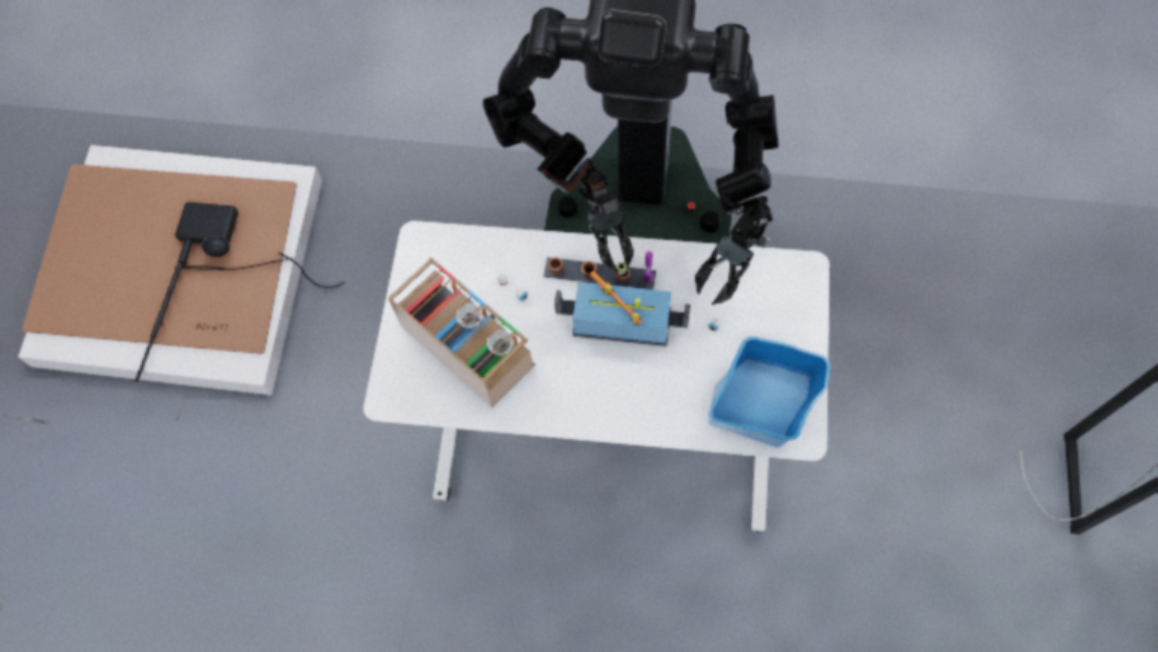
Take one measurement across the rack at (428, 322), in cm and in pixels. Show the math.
True size ≈ 38.6 cm
Opposite edges: (406, 280), (518, 380)
Apparent size = √((518 - 406)² + (380 - 280)²) = 150 px
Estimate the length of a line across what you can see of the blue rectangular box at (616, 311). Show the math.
True size ≈ 34.7 cm
Opposite edges: (554, 305), (688, 319)
Apparent size = √((688 - 554)² + (319 - 305)²) = 135 px
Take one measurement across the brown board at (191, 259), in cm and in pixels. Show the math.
True size ≈ 85.7 cm
Opposite edges: (46, 246), (280, 268)
Apparent size = √((280 - 46)² + (268 - 246)²) = 235 px
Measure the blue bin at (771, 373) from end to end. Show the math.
True size ≈ 25.7 cm
Opposite edges: (753, 439), (785, 344)
Apparent size = √((785 - 753)² + (439 - 344)²) = 100 px
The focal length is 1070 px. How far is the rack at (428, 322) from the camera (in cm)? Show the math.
Distance from the camera = focal length · true size / apparent size = 1070 · 38.6 / 150 = 275.3 cm
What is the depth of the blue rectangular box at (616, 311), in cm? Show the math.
Distance from the camera = focal length · true size / apparent size = 1070 · 34.7 / 135 = 275.0 cm
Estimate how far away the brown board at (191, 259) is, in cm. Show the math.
Distance from the camera = focal length · true size / apparent size = 1070 · 85.7 / 235 = 390.2 cm
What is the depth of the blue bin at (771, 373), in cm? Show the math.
Distance from the camera = focal length · true size / apparent size = 1070 · 25.7 / 100 = 275.0 cm
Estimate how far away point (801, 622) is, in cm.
327.5
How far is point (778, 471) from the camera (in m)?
3.472
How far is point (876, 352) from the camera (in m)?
3.631
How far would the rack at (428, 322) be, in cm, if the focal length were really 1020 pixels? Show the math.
Distance from the camera = focal length · true size / apparent size = 1020 · 38.6 / 150 = 262.5 cm
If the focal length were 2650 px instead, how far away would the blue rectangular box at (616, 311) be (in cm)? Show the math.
Distance from the camera = focal length · true size / apparent size = 2650 · 34.7 / 135 = 681.1 cm
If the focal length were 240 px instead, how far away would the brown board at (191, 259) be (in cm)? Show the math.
Distance from the camera = focal length · true size / apparent size = 240 · 85.7 / 235 = 87.5 cm
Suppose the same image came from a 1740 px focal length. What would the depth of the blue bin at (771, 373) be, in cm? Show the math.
Distance from the camera = focal length · true size / apparent size = 1740 · 25.7 / 100 = 447.2 cm
